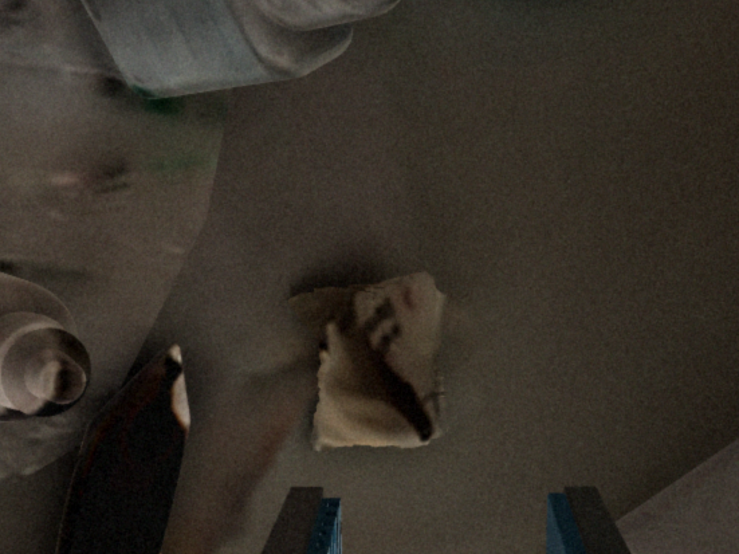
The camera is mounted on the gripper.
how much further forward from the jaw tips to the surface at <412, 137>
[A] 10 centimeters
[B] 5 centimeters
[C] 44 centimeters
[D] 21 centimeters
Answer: [A]
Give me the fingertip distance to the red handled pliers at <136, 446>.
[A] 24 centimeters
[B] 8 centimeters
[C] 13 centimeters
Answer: [B]
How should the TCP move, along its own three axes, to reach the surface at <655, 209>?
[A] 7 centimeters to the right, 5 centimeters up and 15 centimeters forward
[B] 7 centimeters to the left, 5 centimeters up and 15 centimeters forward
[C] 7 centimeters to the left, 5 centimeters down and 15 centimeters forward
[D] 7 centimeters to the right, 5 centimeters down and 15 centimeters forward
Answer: [A]
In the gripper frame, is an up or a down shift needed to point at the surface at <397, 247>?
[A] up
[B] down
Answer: [A]
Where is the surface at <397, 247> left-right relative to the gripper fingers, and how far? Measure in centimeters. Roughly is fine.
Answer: 1 centimeter to the left.
